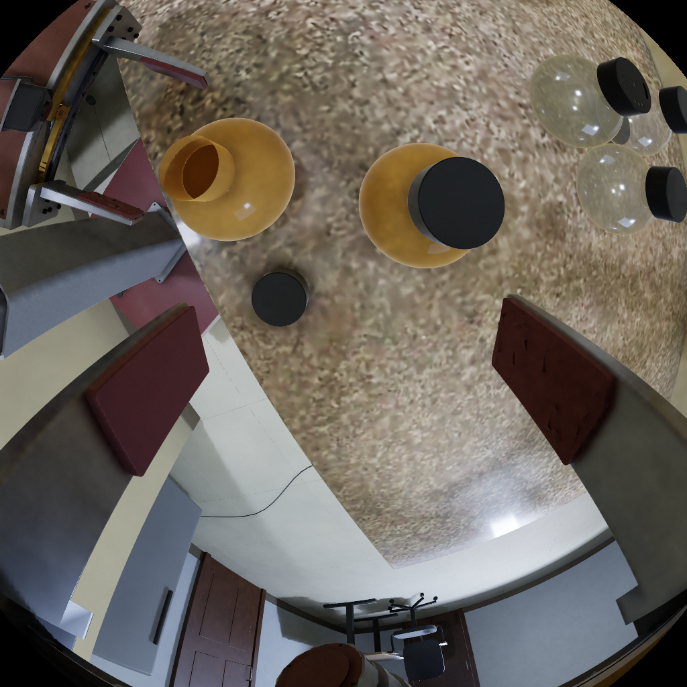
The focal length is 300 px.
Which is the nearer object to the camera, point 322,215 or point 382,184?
point 382,184

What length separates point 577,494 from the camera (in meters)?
0.382

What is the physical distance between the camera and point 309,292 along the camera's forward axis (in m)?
0.230

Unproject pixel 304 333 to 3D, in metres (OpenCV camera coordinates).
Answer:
(-0.032, -0.008, 0.245)

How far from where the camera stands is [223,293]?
0.228 m

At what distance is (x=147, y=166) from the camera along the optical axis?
0.625m

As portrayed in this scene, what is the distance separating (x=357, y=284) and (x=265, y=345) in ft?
0.304

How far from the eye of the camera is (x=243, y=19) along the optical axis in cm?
12.9

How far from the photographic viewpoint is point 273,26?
5.30 inches

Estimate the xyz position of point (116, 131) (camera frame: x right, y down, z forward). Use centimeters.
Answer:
(-88.6, -82.6, 71.5)

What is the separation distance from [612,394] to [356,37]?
268mm

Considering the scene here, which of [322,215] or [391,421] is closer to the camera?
[322,215]

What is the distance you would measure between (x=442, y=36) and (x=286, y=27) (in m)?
0.124

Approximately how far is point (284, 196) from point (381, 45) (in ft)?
0.512

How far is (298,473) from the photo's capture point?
1.522 metres

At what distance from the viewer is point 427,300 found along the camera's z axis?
23.4 cm
